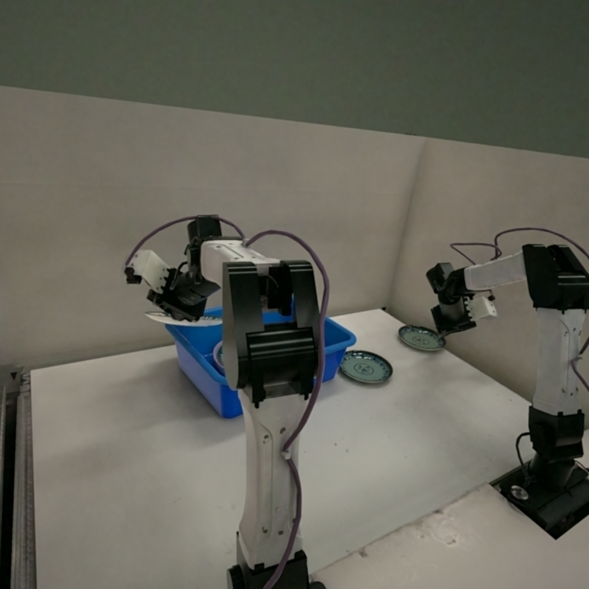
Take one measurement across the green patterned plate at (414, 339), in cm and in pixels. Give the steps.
True size ≈ 15.0 cm
Edge pixels: (398, 330), (445, 344)
Apparent size = √((445 − 398)² + (344 − 330)²) = 49 px
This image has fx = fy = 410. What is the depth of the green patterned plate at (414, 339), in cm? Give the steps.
Depth = focal length × true size ÷ apparent size = 410 × 15.0 ÷ 49 = 125.5 cm
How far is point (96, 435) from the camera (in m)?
0.799
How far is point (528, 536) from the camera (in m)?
0.696
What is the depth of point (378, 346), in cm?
125.4
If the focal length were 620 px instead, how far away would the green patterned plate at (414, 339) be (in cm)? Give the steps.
Depth = focal length × true size ÷ apparent size = 620 × 15.0 ÷ 49 = 189.8 cm
